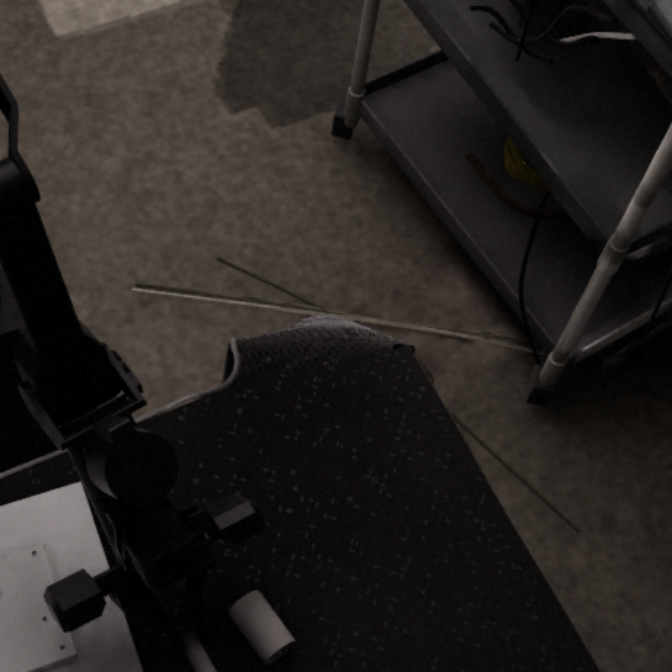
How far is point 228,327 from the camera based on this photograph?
2.201 meters

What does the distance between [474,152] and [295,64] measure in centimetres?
43.9

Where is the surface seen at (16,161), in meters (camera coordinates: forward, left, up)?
(0.918, 0.226, 0.124)

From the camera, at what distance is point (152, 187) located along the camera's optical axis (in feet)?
7.638

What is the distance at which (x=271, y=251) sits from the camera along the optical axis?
2286mm

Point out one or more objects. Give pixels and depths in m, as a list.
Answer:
- cart (580, 137): 1.899 m
- thick grey cylinder (267, 623): 1.109 m

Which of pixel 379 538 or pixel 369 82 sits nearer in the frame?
pixel 379 538

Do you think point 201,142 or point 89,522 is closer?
point 89,522

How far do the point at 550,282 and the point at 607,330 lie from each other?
12.8 centimetres

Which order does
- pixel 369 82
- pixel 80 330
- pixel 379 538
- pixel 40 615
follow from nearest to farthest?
pixel 80 330 → pixel 40 615 → pixel 379 538 → pixel 369 82

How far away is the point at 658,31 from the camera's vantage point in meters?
1.496

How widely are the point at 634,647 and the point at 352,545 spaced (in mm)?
970

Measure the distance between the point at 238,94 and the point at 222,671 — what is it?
1540 millimetres

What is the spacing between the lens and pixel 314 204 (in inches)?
92.37

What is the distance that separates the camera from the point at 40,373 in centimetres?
99.6

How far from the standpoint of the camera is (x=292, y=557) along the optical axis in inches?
46.27

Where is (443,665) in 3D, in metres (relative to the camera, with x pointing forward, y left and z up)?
(1.138, -0.097, -0.297)

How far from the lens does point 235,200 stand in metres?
2.333
